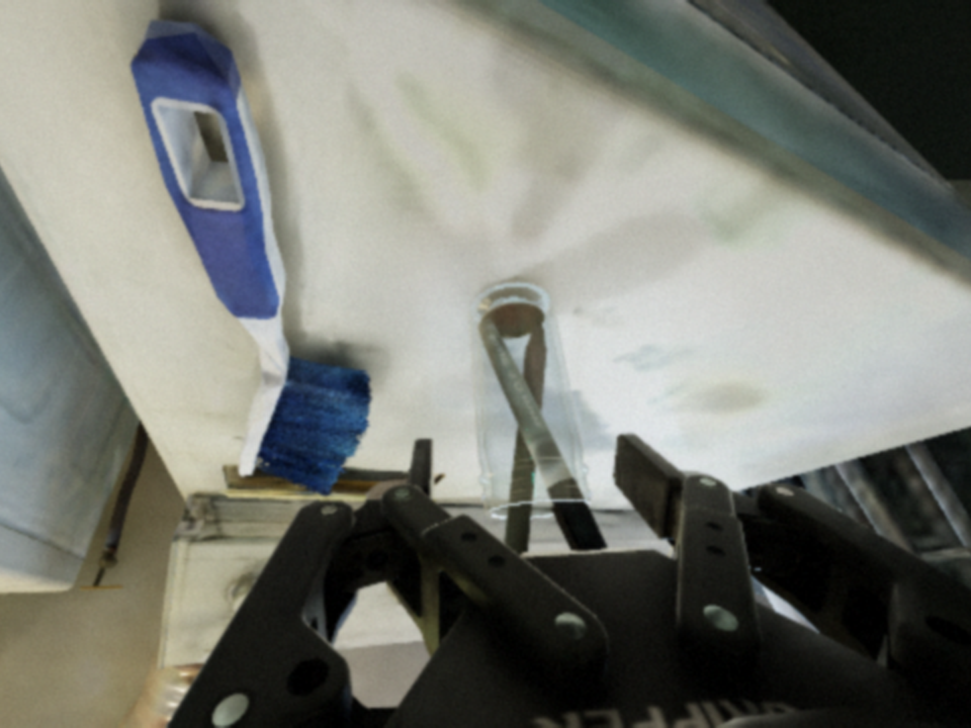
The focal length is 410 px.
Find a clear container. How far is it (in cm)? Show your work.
Pixel: (514, 316)
Edges: (497, 285), (541, 517)
Span in pixels = sqrt((541 - 497)**2 + (517 - 285)**2) = 236 px
True span ~ 10.8 cm
Distance = focal length * true span / span in pixels = 410 * 10.8 / 236 = 18.8 cm
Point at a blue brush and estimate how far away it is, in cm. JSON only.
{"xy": [227, 233], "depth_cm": 13.5}
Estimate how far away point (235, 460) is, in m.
0.374
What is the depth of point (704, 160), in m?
0.144
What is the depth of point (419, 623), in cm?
9.7
